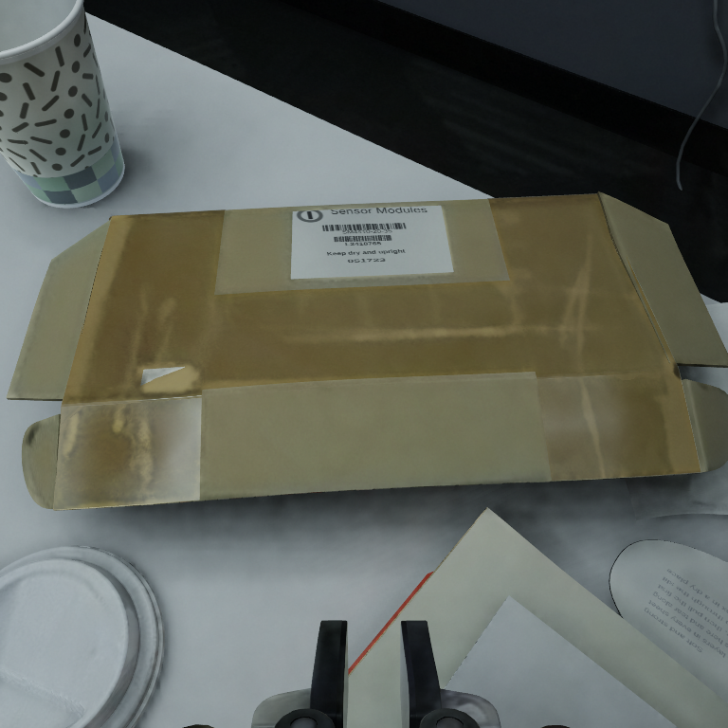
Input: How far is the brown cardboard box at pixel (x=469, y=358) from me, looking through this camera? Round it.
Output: around 29 centimetres
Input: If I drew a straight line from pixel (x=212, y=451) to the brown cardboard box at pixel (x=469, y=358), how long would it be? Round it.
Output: around 11 centimetres
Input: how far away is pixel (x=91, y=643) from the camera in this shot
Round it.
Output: around 27 centimetres
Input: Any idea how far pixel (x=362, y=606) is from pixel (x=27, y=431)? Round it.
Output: around 16 centimetres
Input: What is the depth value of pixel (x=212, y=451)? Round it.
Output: around 27 centimetres
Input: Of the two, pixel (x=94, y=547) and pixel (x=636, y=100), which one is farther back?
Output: pixel (x=636, y=100)
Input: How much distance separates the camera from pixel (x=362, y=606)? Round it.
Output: around 30 centimetres
